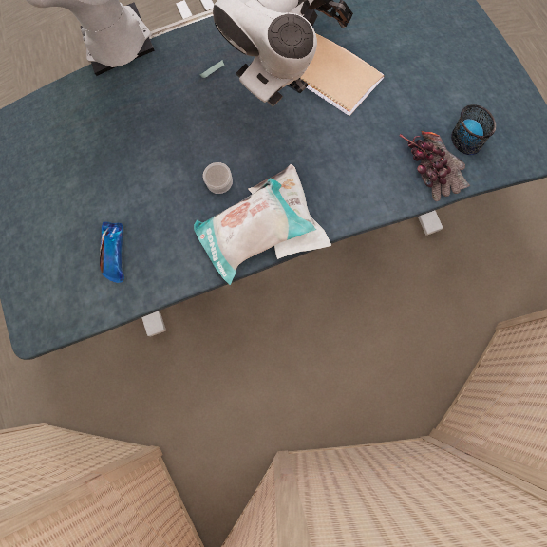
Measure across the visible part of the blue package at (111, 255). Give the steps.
Real span ≈ 14.0 cm
Edge pixels: (110, 222), (112, 281)
Span in pixels = √((112 - 110)² + (281 - 222)²) = 59 px
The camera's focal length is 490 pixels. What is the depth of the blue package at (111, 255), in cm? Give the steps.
Distance from the camera = focal length × real span / span in pixels = 490 × 14.0 / 59 = 116.3 cm
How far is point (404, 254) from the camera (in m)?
1.709
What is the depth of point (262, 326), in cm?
177.4
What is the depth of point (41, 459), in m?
1.342
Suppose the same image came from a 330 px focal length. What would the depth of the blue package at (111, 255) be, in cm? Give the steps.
Distance from the camera = focal length × real span / span in pixels = 330 × 14.0 / 59 = 78.3 cm
